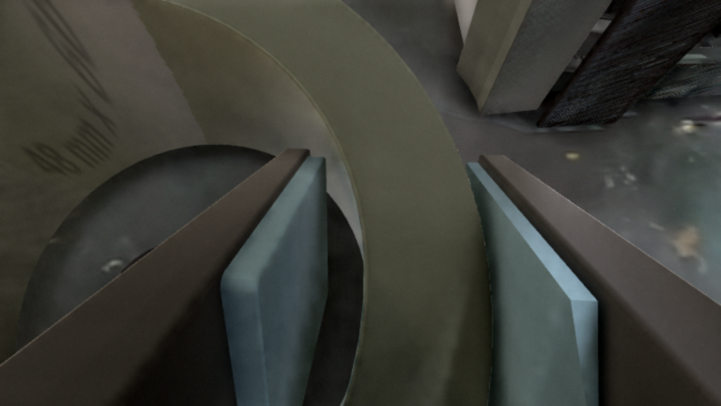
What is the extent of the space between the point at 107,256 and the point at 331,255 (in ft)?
0.225

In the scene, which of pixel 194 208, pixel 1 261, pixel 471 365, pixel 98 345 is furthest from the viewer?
pixel 194 208

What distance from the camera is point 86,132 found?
0.293 ft

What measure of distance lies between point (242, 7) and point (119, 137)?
0.060m

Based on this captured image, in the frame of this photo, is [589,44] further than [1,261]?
Yes

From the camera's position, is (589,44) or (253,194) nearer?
(253,194)

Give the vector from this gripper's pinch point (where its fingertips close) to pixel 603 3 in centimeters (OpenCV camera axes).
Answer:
(4.8, -4.9, 1.2)

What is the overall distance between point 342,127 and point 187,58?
0.041 m

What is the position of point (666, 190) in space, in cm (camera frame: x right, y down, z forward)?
(9.6, -0.4, 11.6)

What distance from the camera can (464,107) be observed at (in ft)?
0.419

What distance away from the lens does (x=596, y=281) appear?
2.9 centimetres

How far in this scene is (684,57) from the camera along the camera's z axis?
3.93 inches

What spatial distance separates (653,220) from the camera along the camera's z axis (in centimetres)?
11.3

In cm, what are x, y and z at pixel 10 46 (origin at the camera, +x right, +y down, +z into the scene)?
(-6.2, -2.8, 6.5)

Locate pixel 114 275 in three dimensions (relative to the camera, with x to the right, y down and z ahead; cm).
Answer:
(-7.4, 2.2, 11.1)

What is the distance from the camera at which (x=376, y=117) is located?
5.2 centimetres

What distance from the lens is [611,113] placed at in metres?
0.115

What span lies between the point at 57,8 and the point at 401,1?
4.59 inches

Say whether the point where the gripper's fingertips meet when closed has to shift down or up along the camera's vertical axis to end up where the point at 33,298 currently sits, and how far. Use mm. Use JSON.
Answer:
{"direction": "down", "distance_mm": 23}

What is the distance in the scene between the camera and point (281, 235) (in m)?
0.036

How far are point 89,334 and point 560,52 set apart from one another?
110 millimetres

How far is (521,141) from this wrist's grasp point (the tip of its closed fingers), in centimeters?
7.7

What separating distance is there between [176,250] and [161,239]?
0.095m

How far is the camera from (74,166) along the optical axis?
0.095 metres

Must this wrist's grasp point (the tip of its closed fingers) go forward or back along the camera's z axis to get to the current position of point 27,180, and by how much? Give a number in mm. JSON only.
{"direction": "forward", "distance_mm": 19}

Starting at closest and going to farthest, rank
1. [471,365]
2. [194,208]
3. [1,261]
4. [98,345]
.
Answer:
1. [98,345]
2. [471,365]
3. [1,261]
4. [194,208]

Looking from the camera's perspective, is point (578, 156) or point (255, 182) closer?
point (255, 182)
